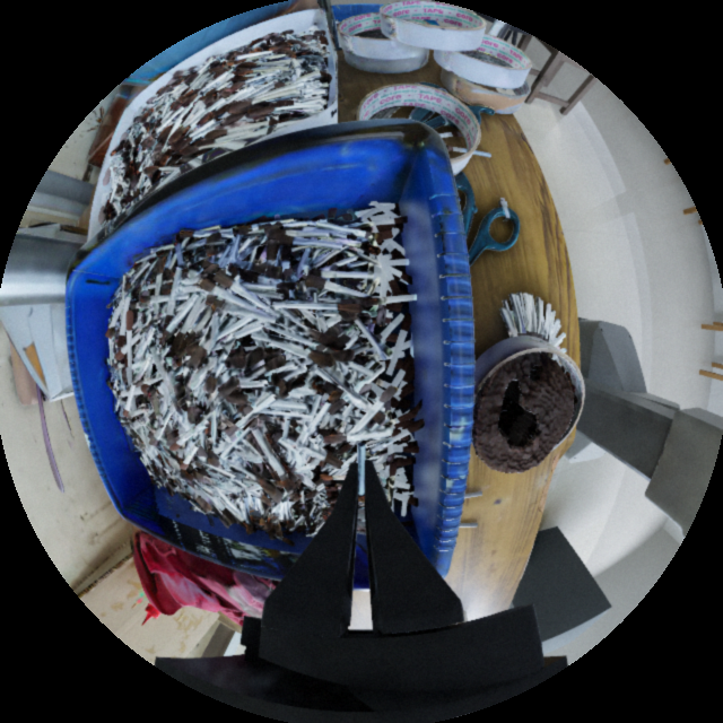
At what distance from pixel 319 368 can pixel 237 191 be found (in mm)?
112

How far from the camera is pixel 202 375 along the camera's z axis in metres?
0.109

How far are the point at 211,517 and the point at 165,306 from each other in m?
0.177

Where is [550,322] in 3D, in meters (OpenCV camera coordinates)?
(0.130, -0.027, 0.140)

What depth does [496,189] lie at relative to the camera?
139 mm

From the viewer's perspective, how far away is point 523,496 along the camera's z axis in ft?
0.567

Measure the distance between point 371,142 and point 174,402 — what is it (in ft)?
0.515

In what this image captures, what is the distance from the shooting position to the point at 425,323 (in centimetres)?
11.8

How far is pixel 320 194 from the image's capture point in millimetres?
127

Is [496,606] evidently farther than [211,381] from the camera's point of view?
Yes

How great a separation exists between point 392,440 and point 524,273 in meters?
0.145

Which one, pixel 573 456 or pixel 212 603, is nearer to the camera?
pixel 212 603

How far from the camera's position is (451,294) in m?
0.088

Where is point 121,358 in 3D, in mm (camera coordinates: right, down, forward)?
(-162, -2, 117)

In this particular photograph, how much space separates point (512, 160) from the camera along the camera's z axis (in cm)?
13.2

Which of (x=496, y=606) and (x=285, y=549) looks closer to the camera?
(x=285, y=549)

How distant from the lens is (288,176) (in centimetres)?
10.5
